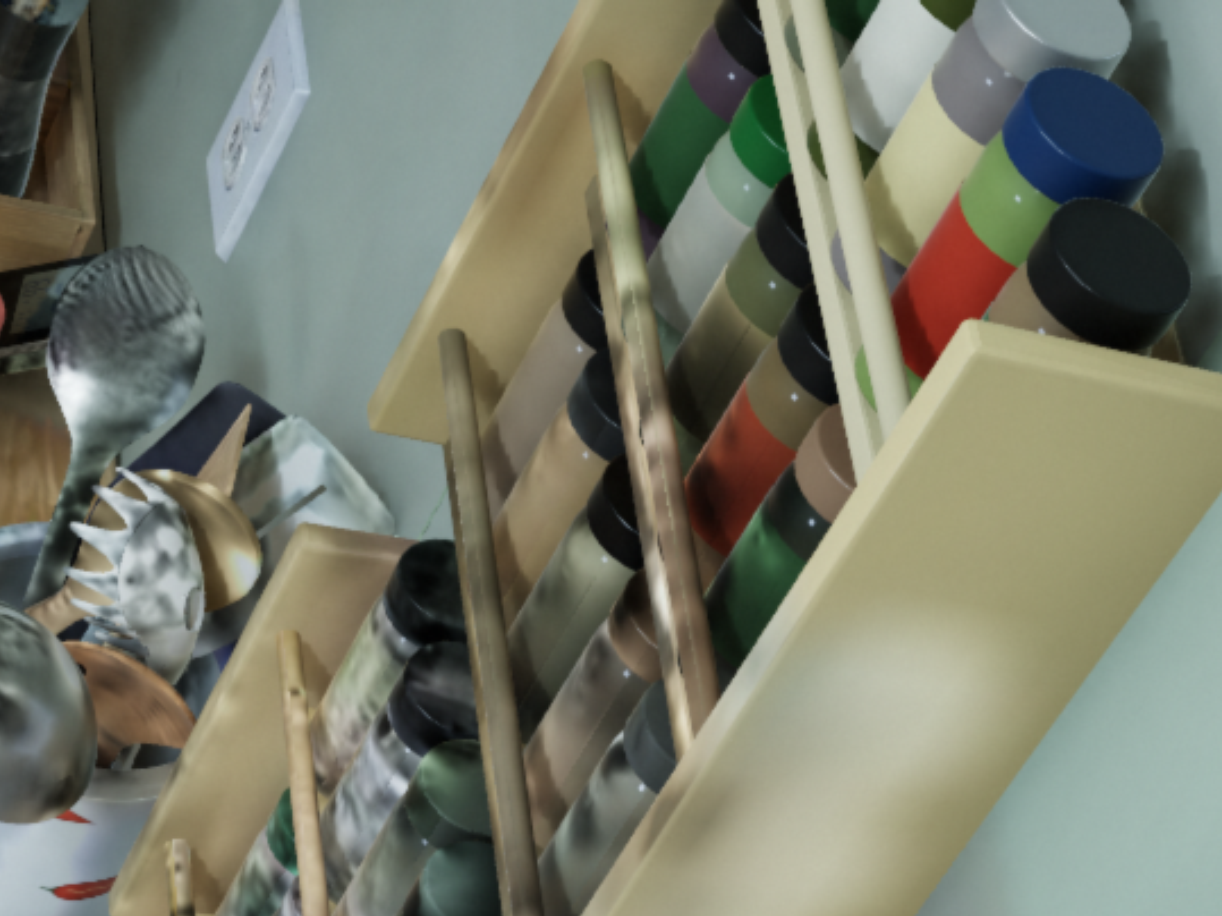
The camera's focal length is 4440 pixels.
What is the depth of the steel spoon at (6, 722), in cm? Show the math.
Actual size ≈ 8.7 cm
Edge pixels: (6, 603), (6, 823)
Size in pixels = 823 - 603 = 220 px
Depth = focal length × actual size / size in pixels = 4440 × 8.7 / 220 = 175.6 cm
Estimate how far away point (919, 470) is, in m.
1.169
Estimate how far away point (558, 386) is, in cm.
150.5
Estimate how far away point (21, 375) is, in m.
2.184
